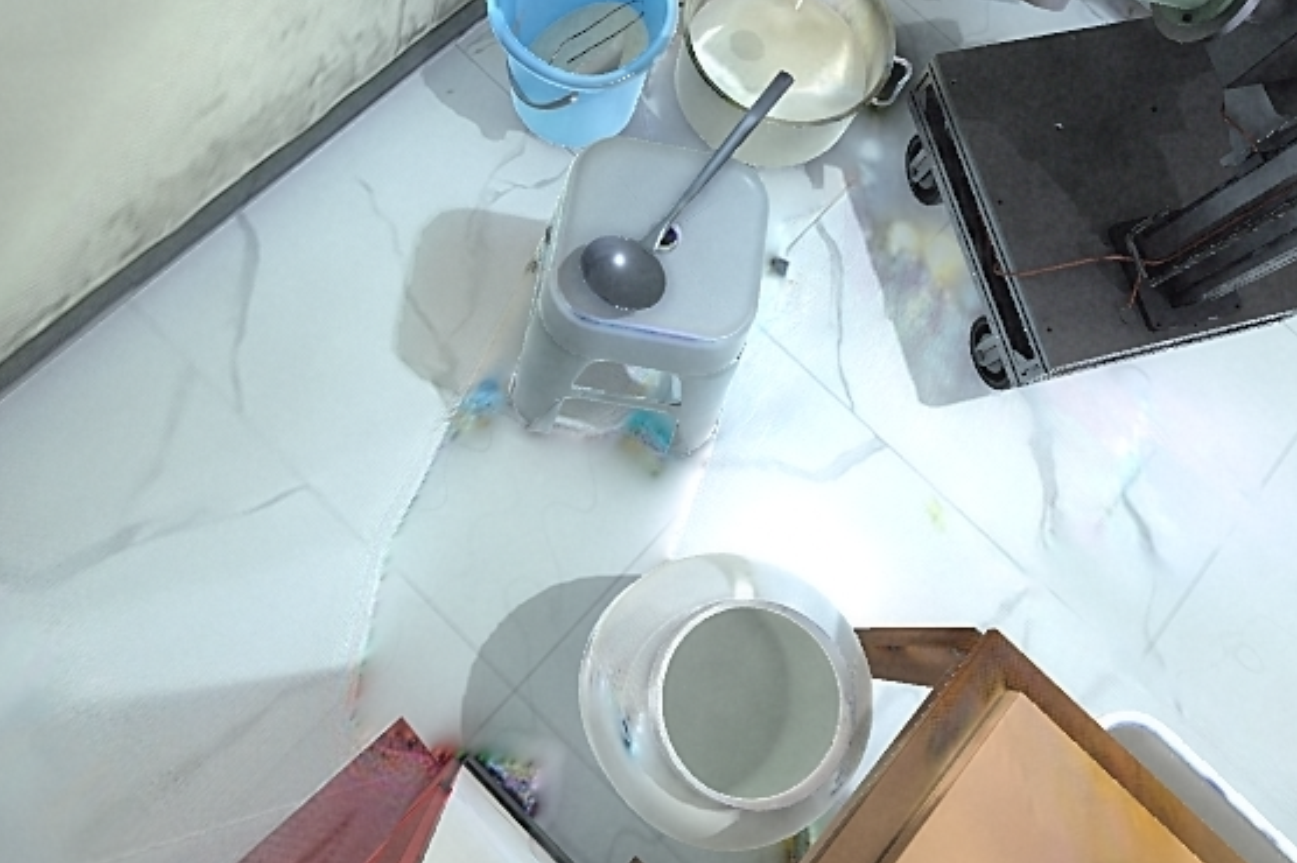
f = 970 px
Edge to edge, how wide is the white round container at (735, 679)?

I'd say 0.4 meters.

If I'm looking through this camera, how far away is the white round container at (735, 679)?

Around 1.7 meters.

